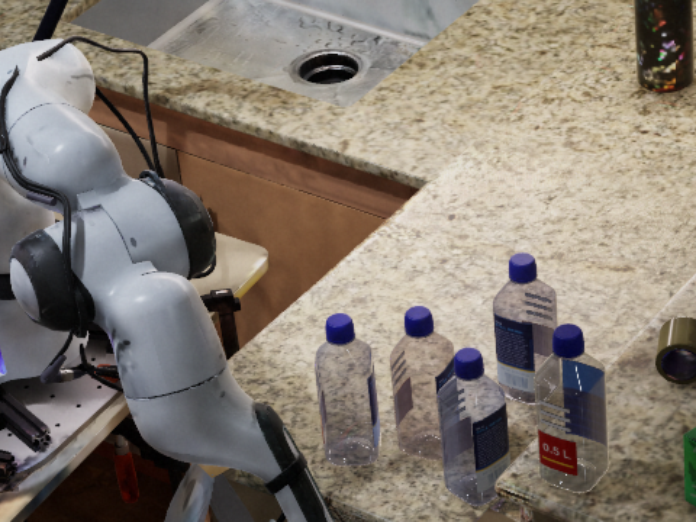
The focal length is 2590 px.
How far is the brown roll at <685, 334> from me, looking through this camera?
2.70 m
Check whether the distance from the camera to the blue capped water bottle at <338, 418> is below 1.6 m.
nope
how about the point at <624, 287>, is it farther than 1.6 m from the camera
yep
